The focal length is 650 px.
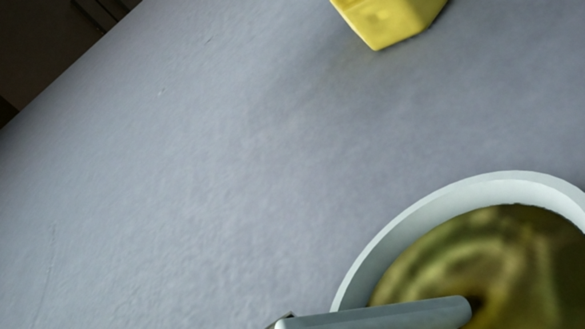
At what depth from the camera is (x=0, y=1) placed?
1.886m

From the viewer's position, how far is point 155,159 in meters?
0.280

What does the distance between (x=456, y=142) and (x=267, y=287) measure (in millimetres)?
55

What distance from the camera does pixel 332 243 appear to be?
5.85 inches

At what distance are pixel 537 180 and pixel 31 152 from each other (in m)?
0.474

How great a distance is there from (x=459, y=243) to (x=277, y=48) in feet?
0.619

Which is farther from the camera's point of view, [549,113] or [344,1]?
[344,1]

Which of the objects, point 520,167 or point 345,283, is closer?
point 345,283

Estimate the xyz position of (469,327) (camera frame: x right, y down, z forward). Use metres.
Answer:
(0.023, 0.021, 0.085)

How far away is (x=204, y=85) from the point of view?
1.011 ft

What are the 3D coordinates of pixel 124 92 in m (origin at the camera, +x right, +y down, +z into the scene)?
(-0.109, -0.047, 0.420)

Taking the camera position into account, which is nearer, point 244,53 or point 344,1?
point 344,1

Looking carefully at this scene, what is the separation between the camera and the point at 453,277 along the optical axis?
0.304ft

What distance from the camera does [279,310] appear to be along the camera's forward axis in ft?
0.474

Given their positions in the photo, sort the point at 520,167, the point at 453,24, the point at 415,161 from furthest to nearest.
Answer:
the point at 453,24 > the point at 415,161 > the point at 520,167

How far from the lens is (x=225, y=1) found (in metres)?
0.405

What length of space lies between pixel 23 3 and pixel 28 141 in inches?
60.25

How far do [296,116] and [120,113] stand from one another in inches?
7.99

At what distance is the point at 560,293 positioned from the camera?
7.9 centimetres

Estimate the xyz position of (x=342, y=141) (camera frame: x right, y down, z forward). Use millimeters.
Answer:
(14, -6, 178)

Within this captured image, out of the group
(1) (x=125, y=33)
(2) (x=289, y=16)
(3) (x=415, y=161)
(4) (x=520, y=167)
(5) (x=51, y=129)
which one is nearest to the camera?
(4) (x=520, y=167)

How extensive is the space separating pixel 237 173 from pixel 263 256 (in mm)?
52

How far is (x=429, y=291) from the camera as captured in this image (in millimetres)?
94
